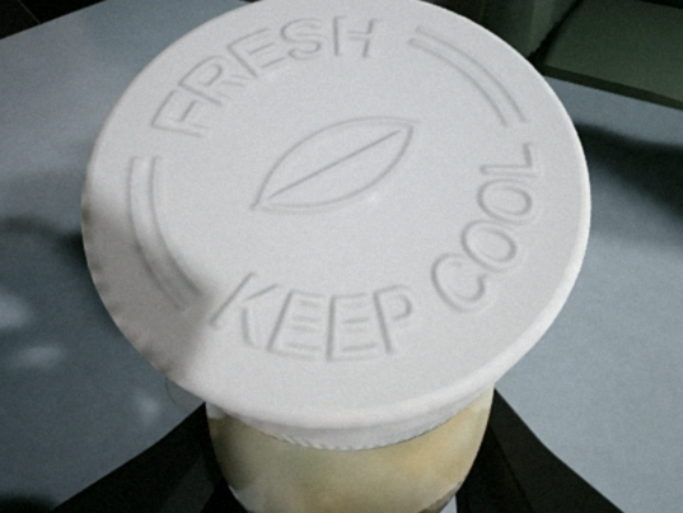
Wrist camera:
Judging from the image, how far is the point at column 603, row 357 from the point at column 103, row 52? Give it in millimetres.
It comes to 485 mm.
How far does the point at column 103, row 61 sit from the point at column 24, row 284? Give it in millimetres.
About 268 mm apart.
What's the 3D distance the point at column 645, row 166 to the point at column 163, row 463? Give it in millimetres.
Straight line: 395 mm.
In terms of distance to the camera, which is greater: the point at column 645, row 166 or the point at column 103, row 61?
Farther: the point at column 103, row 61
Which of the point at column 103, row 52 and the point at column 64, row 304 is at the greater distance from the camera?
The point at column 103, row 52 is further away.
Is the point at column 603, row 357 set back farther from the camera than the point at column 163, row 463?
yes
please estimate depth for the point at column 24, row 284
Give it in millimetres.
It's roughly 301 mm from the lens.
